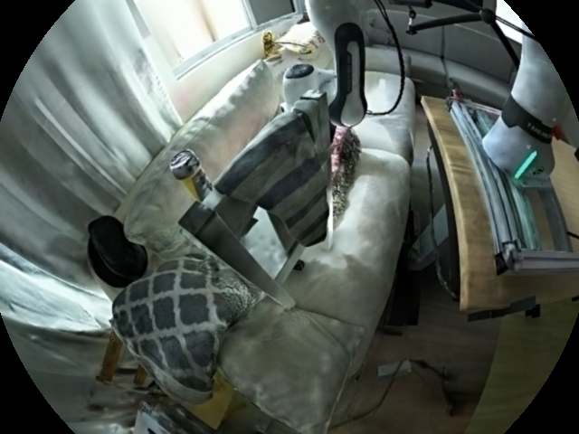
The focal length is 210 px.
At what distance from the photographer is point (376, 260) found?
0.593m

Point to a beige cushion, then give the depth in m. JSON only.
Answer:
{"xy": [306, 390], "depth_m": 0.320}

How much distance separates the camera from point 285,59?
3.082ft

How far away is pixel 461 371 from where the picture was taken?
621 millimetres

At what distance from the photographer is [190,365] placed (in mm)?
331

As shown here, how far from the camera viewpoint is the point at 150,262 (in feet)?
2.253

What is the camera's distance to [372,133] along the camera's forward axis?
0.928m

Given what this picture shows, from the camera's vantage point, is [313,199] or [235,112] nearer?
[313,199]

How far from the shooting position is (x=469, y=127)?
342 mm

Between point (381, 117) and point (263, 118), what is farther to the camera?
point (381, 117)

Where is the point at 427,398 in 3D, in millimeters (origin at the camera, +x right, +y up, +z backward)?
(702, -923, -613)

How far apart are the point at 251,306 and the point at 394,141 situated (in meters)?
0.941

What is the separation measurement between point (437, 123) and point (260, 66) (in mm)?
779

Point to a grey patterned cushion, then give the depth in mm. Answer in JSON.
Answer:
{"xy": [176, 336], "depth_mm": 358}

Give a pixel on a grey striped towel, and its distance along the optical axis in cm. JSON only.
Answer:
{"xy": [289, 192], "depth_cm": 23.3}

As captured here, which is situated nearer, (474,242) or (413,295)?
(474,242)

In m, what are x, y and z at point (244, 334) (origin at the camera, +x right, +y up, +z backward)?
(-0.106, -0.278, -0.434)

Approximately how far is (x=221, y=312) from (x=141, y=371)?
0.609m

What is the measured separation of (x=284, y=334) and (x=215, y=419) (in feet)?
2.015

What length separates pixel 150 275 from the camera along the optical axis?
523mm
